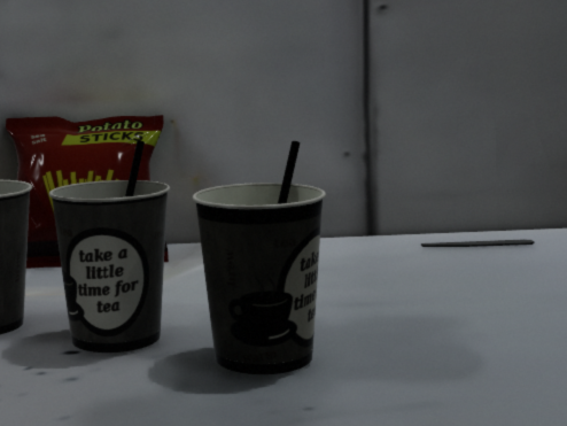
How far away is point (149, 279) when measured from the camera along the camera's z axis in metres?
0.500

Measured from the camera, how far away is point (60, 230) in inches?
19.39

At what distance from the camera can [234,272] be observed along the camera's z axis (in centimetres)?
44.8

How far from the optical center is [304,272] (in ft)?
1.497

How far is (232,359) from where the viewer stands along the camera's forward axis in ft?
1.521

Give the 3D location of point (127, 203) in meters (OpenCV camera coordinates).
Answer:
(-0.085, -0.005, 0.480)

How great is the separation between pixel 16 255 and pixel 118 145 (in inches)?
9.19

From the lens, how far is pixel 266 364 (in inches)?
18.08

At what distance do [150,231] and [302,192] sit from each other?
3.43 inches

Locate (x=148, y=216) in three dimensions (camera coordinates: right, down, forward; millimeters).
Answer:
(-75, 2, 490)

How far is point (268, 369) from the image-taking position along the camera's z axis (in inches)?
18.11

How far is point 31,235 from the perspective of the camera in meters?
0.720

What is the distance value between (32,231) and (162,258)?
250 millimetres

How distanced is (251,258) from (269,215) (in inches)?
0.94

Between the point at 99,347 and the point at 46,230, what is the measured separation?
0.810 feet

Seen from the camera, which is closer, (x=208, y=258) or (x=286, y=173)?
(x=208, y=258)

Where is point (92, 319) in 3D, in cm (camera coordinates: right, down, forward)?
(-10.7, 6.0, 49.4)

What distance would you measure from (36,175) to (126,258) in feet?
0.927

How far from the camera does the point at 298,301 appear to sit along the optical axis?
45.8 cm
